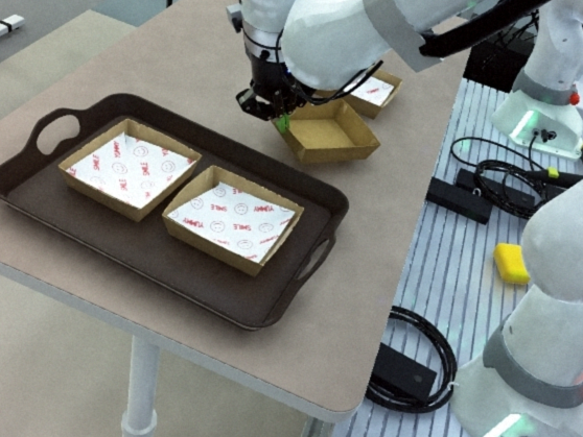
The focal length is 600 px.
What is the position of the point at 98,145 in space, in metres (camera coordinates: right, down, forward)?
(-0.261, -0.099, 0.819)

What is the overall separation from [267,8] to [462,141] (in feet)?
2.674

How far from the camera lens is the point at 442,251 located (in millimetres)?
1057

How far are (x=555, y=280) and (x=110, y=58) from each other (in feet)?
2.634

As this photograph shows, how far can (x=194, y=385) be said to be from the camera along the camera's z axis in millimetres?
1628

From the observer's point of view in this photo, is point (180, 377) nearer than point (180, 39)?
No

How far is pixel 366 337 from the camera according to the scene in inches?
28.31

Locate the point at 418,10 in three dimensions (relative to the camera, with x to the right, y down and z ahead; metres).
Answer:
(0.111, -0.182, 0.528)

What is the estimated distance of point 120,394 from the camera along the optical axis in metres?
1.563

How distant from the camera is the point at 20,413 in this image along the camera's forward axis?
1472 millimetres

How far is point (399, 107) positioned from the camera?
113.1cm

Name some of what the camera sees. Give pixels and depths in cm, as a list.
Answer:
- white printed paper [124,166]: 83.2 cm
- brown paper box [205,244]: 73.6 cm

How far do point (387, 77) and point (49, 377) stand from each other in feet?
3.699

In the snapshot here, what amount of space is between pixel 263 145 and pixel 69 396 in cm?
96.1

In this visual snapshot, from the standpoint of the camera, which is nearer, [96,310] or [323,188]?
[96,310]

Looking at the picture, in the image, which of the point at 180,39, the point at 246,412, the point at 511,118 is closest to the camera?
the point at 180,39

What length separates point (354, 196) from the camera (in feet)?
2.983

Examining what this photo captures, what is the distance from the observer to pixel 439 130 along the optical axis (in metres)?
1.102
